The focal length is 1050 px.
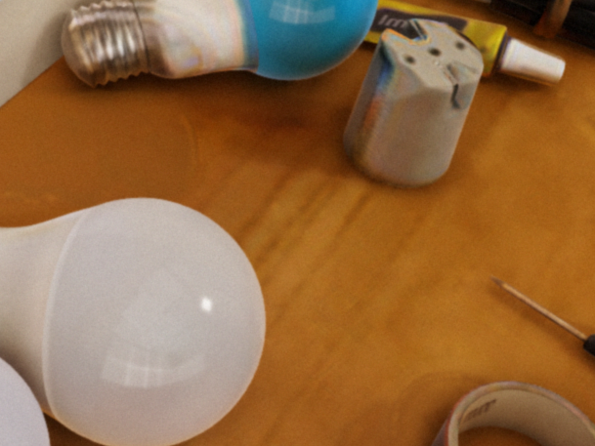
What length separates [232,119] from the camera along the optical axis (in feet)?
1.135

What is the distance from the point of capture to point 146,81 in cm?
35.0

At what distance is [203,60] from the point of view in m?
0.335

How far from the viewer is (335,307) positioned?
30.1cm

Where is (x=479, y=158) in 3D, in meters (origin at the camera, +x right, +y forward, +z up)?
(0.060, 0.356, 0.022)

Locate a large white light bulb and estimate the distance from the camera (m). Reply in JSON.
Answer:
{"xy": [137, 356], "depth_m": 0.220}

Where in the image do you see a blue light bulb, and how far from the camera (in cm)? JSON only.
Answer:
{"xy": [194, 15], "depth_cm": 32.6}

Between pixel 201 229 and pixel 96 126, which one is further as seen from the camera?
pixel 96 126

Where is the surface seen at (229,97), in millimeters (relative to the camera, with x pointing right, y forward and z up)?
(-23, 353, 42)

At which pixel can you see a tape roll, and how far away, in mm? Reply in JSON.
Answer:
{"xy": [574, 443], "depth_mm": 274}

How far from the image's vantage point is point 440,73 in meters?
0.314

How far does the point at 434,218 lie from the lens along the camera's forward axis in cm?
33.3

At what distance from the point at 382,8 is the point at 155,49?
0.323 feet

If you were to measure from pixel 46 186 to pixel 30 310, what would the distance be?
9.0 cm

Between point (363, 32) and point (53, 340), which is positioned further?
point (363, 32)

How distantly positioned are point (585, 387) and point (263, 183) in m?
0.111

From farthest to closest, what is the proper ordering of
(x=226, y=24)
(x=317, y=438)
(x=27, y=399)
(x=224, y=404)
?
(x=226, y=24) → (x=317, y=438) → (x=224, y=404) → (x=27, y=399)

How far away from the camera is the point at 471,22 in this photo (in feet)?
1.244

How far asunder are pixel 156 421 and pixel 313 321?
0.258ft

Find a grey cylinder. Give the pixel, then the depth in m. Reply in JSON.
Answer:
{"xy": [430, 64], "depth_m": 0.316}

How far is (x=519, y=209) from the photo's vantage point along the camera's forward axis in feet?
1.127
